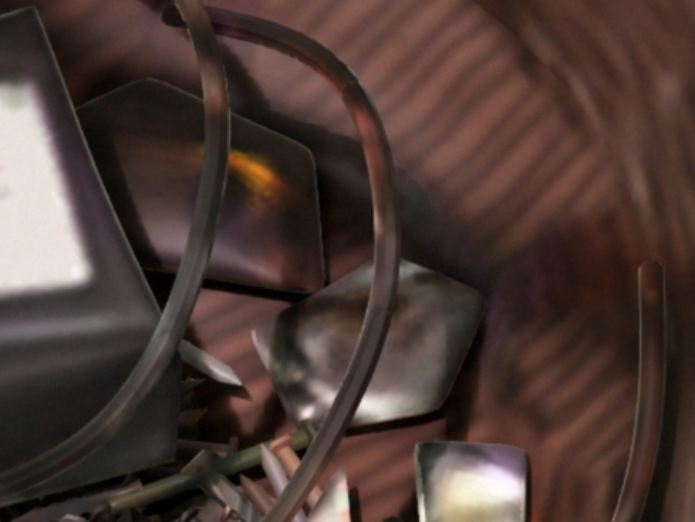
The range from the camera to the shiny rectangular plate seen at (458, 488) is 56.9 cm.
The depth of point (336, 174) is 60.6 cm.
The distance of the shiny rectangular plate seen at (458, 488) from point (660, 333) is about 3.6 cm.
